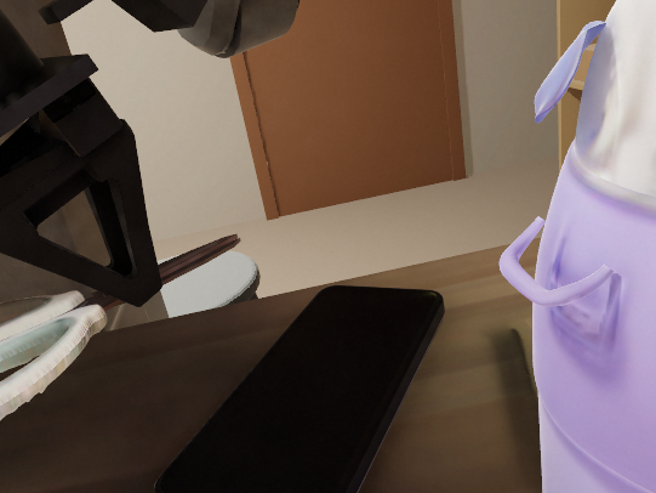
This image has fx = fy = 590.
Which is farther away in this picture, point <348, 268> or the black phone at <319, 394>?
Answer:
point <348, 268>
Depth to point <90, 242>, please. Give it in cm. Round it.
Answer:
42 centimeters
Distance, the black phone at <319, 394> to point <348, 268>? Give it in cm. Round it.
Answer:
189 centimeters
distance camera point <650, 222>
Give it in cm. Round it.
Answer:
9 centimeters
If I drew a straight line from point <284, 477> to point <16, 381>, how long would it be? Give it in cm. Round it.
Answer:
10 centimeters
